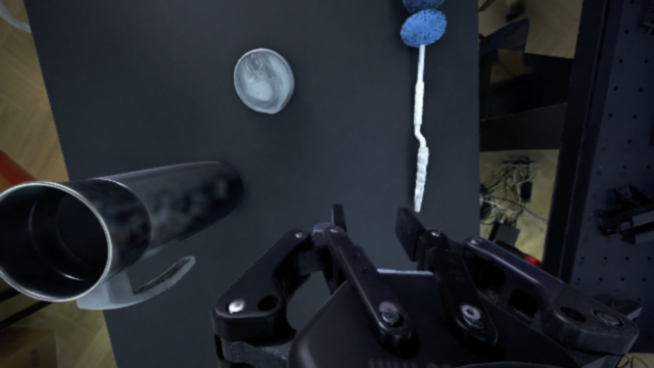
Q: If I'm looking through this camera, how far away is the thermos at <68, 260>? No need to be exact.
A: Around 18 centimetres.
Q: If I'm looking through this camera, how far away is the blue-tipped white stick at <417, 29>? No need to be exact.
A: Around 30 centimetres.
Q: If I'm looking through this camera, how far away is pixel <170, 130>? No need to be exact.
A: Around 36 centimetres.
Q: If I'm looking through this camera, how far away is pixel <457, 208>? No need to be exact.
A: Around 38 centimetres.
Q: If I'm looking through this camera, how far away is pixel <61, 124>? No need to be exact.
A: Around 36 centimetres.
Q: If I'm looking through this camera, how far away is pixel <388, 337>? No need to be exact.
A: Around 6 centimetres.
